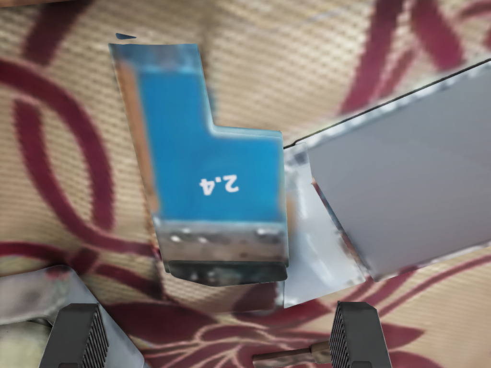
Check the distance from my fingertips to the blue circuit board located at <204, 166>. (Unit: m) Around 0.042 m.
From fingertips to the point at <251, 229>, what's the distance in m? Around 0.042 m.
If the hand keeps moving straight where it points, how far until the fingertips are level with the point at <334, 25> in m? Around 0.039 m.
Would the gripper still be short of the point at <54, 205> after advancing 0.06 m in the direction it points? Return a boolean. False
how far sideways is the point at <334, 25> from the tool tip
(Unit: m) 0.027 m to the right.
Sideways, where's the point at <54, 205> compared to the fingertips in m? 0.052 m to the left.
